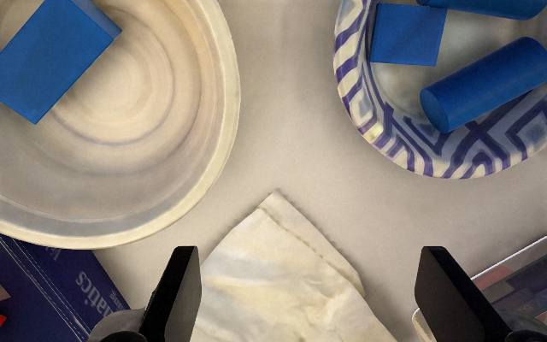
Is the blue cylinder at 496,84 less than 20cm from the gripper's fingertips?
Yes.
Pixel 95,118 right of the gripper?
No.
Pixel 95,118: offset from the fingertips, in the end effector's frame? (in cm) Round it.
12cm left, 3cm up, 10cm forward.
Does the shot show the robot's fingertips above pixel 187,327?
Yes.
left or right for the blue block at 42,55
Left.
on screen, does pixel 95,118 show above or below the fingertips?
Above.
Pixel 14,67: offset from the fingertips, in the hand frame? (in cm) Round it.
13cm left, 6cm up, 6cm forward.
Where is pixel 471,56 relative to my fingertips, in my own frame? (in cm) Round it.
11cm right, 6cm up, 12cm forward.
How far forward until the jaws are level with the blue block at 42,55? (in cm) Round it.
6cm.
